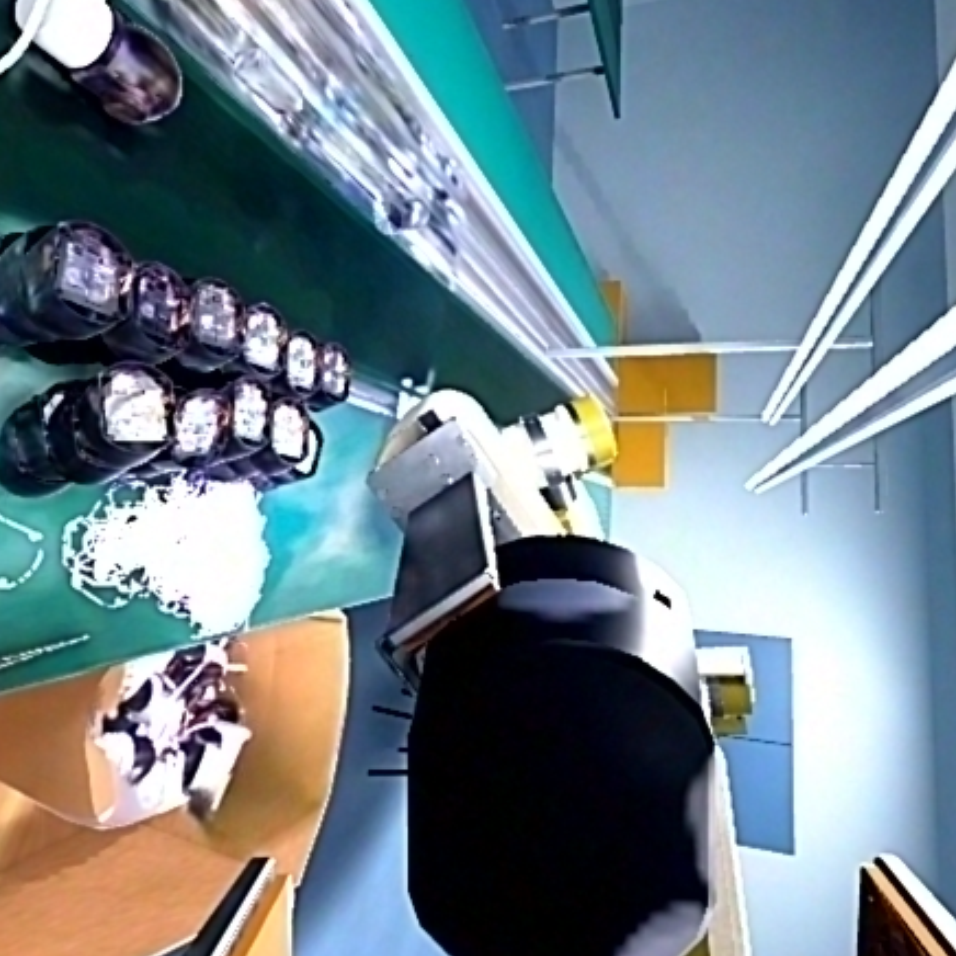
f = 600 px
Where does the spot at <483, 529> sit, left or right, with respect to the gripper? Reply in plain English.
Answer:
I'm going with left.
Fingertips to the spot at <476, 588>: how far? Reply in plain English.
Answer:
That's about 0.061 meters.
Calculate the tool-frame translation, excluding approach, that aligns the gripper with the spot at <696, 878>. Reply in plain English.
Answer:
It's 0.027 meters right and 0.013 meters down.
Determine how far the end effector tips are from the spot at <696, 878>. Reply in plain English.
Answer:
0.043 meters.
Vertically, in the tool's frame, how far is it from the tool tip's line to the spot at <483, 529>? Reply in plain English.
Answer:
0.052 meters up.
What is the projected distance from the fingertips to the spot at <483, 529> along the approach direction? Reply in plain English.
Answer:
That'd be 0.063 meters.
